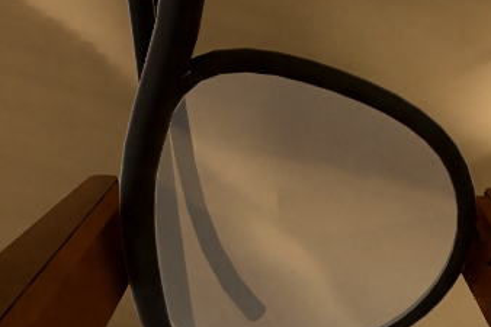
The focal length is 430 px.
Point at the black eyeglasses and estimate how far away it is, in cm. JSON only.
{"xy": [395, 243], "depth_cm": 5.9}
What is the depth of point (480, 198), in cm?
6.3
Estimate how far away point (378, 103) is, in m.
0.049
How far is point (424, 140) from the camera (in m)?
0.052
